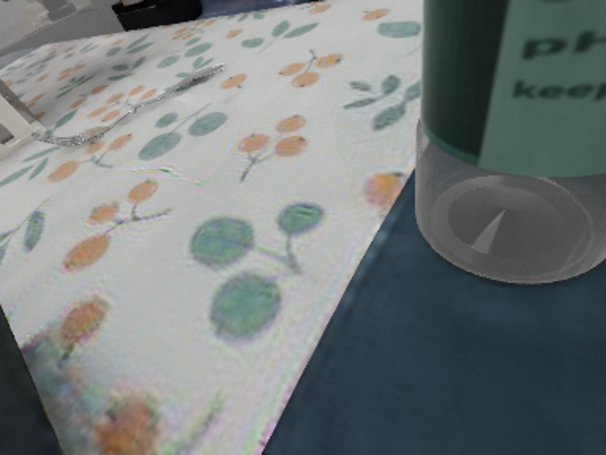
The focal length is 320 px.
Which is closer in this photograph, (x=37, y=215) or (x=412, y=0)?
(x=37, y=215)

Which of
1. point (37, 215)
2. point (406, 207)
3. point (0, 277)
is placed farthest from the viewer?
point (37, 215)

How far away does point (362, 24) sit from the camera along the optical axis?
28.0 centimetres

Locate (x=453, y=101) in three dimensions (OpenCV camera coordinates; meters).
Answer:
(0.034, -0.029, 0.076)

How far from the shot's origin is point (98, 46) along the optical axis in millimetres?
517

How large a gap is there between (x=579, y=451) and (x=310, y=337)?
0.071m

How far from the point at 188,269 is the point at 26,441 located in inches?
3.13

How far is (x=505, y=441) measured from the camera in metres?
0.085

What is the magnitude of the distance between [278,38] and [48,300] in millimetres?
293

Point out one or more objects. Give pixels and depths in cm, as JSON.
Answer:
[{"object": "silver fork", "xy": [98, 130], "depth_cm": 27.6}]

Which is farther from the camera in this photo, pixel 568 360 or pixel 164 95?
pixel 164 95

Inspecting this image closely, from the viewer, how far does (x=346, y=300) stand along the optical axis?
0.392ft

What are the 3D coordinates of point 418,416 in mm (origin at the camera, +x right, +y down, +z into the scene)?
(32, 52, 92)

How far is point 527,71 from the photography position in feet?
0.203

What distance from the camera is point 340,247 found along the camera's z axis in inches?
5.30

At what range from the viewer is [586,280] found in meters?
0.107

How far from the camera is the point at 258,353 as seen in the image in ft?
0.368

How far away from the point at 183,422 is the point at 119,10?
35.69 inches
